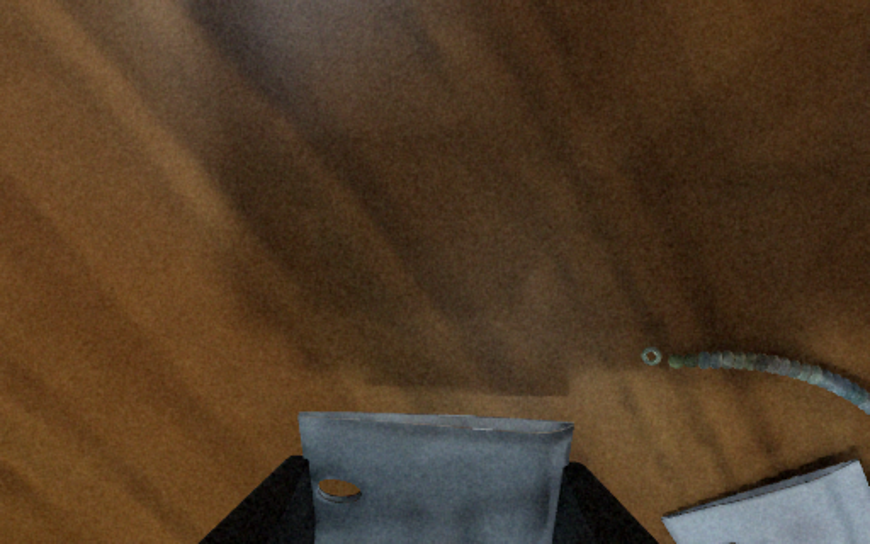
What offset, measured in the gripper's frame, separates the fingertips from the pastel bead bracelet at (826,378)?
6.6 cm right, then 0.1 cm up, then 2.7 cm forward
